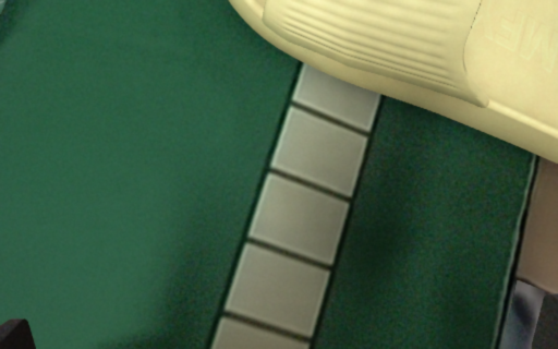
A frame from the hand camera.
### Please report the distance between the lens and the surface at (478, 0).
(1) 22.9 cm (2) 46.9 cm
(1) 22.9 cm

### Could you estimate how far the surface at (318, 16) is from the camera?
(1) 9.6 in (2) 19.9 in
(1) 9.6 in

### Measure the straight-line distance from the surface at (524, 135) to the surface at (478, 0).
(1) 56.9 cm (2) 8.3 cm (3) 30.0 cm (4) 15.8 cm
(2) 8.3 cm

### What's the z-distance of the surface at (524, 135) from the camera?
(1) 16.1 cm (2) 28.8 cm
(2) 28.8 cm

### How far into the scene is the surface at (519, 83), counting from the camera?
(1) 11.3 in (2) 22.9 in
(1) 11.3 in

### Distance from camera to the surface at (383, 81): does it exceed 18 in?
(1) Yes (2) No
(2) No

